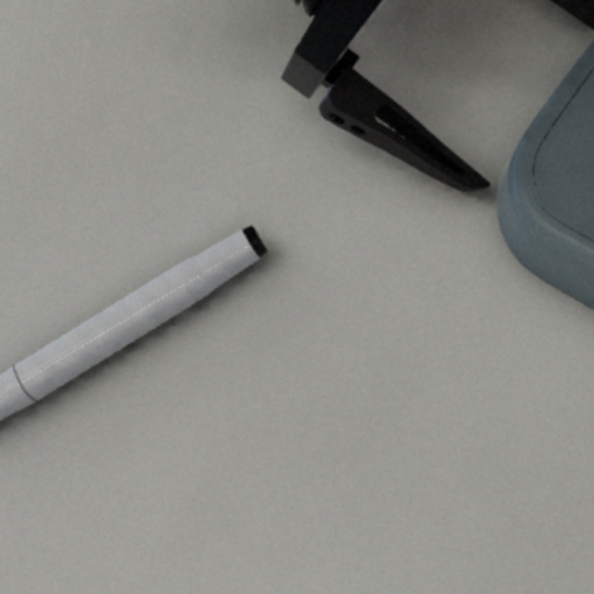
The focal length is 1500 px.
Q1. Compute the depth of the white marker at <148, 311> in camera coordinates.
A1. 24.3 in

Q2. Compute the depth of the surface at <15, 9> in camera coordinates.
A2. 28.7 in

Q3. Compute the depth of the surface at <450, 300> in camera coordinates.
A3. 23.4 in

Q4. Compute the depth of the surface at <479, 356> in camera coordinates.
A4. 22.9 in

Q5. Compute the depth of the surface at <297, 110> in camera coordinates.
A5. 25.8 in

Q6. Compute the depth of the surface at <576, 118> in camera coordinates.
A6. 22.9 in

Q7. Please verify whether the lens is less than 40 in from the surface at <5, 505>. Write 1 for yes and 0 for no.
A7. 1

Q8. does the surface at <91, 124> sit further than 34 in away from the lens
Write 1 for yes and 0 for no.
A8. 0

